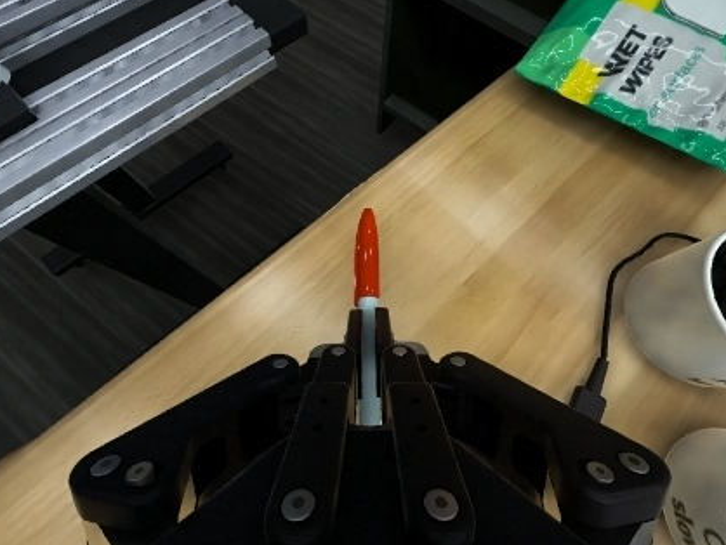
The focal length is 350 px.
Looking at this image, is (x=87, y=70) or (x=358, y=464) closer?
(x=358, y=464)

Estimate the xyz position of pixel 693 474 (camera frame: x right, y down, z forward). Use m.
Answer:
(0.158, 0.096, 0.168)

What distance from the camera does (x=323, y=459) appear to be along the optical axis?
0.236ft

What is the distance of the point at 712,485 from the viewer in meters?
0.158

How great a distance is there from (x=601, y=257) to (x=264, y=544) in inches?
9.55

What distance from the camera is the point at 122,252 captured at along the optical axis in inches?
23.13

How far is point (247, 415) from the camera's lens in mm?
112

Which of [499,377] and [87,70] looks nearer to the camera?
[499,377]

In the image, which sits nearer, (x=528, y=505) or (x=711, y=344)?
(x=528, y=505)

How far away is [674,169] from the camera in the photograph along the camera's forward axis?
244 millimetres

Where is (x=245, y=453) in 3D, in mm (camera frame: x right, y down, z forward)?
(-35, 54, 108)

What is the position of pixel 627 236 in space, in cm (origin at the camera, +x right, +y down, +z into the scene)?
(17.7, -2.5, 22.8)

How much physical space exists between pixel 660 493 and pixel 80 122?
42.6 cm

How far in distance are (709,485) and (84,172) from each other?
1.567 ft

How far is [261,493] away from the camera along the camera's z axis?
0.072 meters

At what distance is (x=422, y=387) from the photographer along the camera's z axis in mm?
93

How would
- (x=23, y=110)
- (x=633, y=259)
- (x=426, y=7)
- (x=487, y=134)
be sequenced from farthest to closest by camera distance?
(x=426, y=7), (x=23, y=110), (x=487, y=134), (x=633, y=259)

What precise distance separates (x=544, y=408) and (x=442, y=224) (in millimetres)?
154

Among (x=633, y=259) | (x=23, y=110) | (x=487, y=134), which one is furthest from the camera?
(x=23, y=110)

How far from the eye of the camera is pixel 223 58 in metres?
0.325

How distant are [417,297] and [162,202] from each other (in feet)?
4.046

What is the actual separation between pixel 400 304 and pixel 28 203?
34.3 centimetres

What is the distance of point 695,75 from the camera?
218 mm
